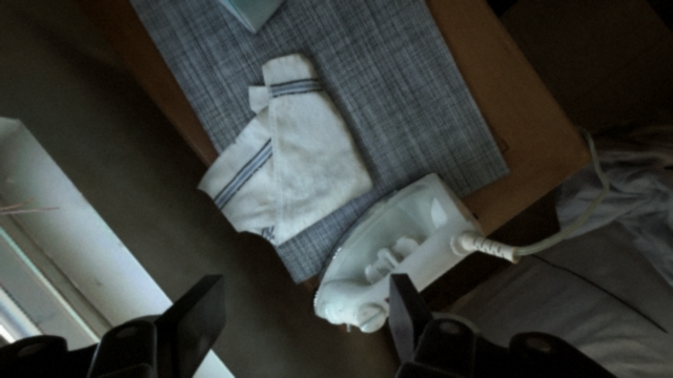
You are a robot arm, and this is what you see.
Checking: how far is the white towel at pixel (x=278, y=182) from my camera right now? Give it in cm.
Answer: 40.8 cm
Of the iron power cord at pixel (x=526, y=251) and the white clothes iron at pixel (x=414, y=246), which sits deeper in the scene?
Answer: The white clothes iron
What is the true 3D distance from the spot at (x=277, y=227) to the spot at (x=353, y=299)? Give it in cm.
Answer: 15.5 cm
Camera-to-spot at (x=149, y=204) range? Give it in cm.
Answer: 39.0 cm
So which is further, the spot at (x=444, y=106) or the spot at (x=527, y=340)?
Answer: The spot at (x=444, y=106)
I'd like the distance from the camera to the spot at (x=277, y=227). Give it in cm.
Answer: 41.6 cm
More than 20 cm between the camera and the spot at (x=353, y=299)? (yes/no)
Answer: Yes
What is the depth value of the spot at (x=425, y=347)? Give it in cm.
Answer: 6.8 cm
